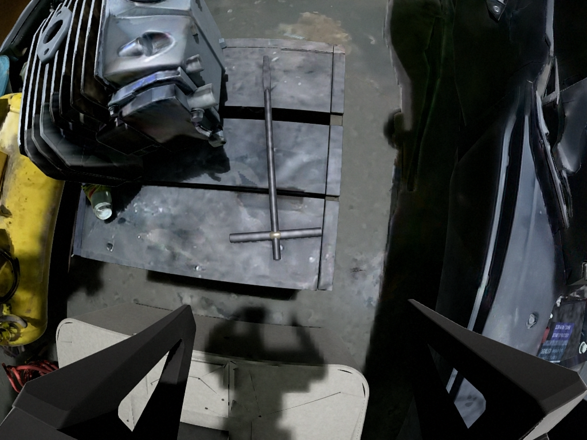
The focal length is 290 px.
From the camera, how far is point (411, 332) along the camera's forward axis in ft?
0.326

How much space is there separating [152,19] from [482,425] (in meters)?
0.251

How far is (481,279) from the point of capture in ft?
0.784

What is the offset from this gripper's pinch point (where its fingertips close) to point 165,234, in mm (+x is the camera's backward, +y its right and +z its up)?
(-148, -126, 26)

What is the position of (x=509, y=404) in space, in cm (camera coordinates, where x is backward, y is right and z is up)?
(-4.2, 4.9, -4.2)

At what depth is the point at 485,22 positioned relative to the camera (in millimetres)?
247

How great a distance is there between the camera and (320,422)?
32.0 centimetres

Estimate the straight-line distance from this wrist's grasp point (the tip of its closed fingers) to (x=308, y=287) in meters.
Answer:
0.145

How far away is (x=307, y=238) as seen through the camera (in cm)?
25.9

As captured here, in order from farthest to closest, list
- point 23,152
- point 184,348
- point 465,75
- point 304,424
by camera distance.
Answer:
point 465,75
point 304,424
point 23,152
point 184,348

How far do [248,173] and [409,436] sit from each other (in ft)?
1.276

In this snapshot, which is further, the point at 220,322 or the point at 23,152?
the point at 220,322

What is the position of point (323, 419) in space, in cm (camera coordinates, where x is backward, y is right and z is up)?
(-32.1, 4.1, -27.1)

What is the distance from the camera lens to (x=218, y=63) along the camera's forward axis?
0.702 ft

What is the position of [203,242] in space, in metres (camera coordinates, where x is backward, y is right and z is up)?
(-0.258, -0.085, -0.021)

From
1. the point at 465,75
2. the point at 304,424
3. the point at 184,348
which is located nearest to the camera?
the point at 184,348

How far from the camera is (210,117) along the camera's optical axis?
0.207 meters

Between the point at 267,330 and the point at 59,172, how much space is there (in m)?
0.406

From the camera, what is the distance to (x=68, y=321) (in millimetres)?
332

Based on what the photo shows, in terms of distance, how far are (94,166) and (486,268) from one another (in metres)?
0.364

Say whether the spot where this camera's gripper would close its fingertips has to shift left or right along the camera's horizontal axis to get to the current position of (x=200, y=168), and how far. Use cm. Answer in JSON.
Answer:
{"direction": "left", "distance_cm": 9.3}

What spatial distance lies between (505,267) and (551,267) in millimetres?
79

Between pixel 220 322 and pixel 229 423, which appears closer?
pixel 229 423

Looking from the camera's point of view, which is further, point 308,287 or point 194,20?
point 308,287

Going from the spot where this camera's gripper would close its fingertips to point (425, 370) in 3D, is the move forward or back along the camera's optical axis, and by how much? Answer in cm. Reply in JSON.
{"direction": "back", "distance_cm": 2.3}

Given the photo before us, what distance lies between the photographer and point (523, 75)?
20.0 cm

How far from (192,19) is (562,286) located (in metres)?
0.447
